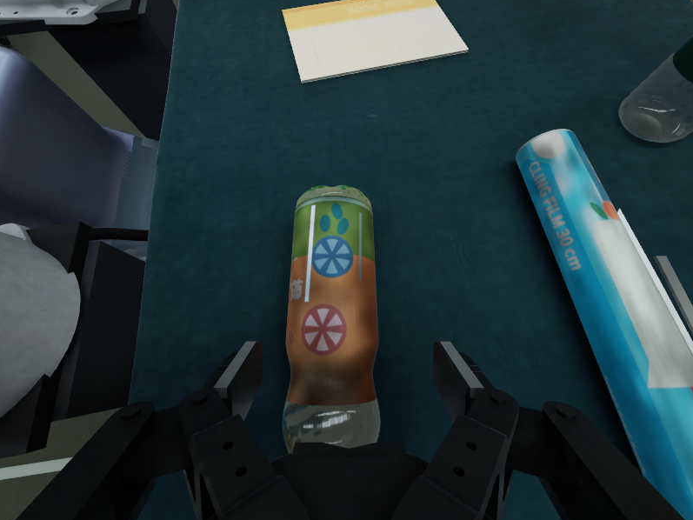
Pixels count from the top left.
<question>Relative to the camera, is the clear water bottle at x=688, y=101 nearer than the plastic wrap roll at x=637, y=306?</question>
<answer>nope</answer>
<question>Estimate the real-world distance between the plastic wrap roll at x=637, y=306 and the booklet at x=398, y=31.</question>
<answer>around 15 inches</answer>
<question>is the booklet at x=398, y=31 behind pixel x=135, y=304 depth-wise</question>
<answer>yep</answer>
<question>If I'm looking through this camera, how far away is pixel x=497, y=485?</question>
<answer>around 3 inches</answer>
<question>Is the camera closer to pixel x=181, y=187 than to pixel x=644, y=308?</question>
<answer>nope</answer>
<question>Checking: how far is the clear water bottle at x=688, y=101 from pixel x=398, y=344?</question>
<answer>around 13 inches</answer>
